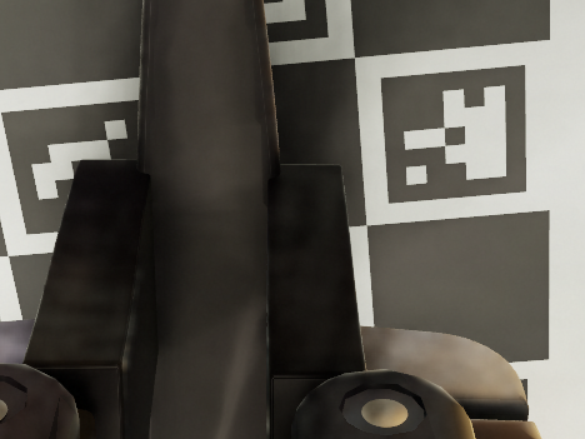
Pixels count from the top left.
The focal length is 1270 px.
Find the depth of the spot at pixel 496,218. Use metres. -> 0.140 m
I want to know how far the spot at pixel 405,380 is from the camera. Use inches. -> 3.4 in
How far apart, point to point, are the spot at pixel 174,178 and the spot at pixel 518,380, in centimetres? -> 4.0 cm
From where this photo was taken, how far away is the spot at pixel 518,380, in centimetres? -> 9.7 cm
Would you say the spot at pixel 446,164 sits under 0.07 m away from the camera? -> No
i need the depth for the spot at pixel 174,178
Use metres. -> 0.120 m
